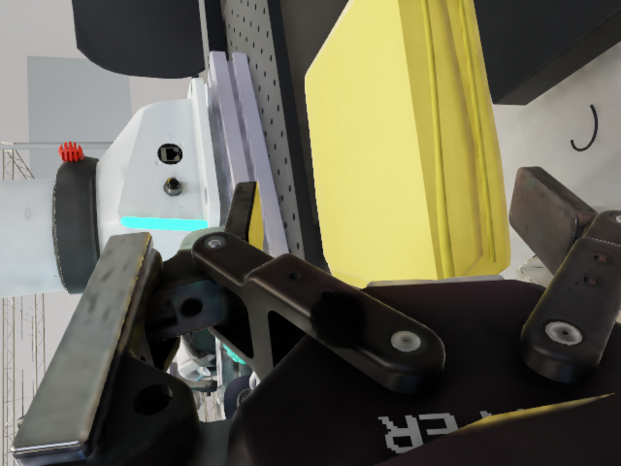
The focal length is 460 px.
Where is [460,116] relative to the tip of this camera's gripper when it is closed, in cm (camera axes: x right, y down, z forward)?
(4.8, -3.8, 5.7)

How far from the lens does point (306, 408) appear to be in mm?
72

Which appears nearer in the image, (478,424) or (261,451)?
(478,424)

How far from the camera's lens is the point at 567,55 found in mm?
815

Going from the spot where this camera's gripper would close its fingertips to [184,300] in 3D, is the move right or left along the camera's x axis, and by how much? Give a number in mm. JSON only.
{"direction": "left", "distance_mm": 56}

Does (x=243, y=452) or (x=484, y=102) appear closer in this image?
(x=243, y=452)

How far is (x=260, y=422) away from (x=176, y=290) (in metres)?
0.048

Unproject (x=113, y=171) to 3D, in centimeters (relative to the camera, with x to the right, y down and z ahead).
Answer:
(-18.3, -5.7, 42.8)

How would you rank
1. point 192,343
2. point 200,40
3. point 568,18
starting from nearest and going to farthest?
point 192,343 < point 568,18 < point 200,40

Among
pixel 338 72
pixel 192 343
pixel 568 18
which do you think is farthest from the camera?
pixel 568 18

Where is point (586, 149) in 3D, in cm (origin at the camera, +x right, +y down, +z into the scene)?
(55.9, -17.0, 93.4)

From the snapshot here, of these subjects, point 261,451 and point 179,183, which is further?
point 179,183

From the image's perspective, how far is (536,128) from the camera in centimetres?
105.4

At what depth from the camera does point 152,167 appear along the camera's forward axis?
0.434 meters

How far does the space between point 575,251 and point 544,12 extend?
3.004ft

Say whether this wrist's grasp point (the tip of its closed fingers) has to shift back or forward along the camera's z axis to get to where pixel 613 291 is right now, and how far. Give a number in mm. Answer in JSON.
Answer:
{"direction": "back", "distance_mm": 87}

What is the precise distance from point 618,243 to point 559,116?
1.036m

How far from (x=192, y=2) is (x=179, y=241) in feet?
4.863

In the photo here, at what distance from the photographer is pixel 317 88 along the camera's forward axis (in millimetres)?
330

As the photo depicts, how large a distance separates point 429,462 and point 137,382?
5.1cm

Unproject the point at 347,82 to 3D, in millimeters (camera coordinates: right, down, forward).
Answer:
(23, -93, 283)

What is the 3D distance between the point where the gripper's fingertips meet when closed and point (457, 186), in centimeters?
6.7

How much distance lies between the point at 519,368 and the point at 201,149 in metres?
0.400

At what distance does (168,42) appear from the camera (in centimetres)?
167.0

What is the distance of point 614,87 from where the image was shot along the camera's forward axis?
34.42 inches

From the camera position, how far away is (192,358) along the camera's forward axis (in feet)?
2.151

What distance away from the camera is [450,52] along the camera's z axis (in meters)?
0.231
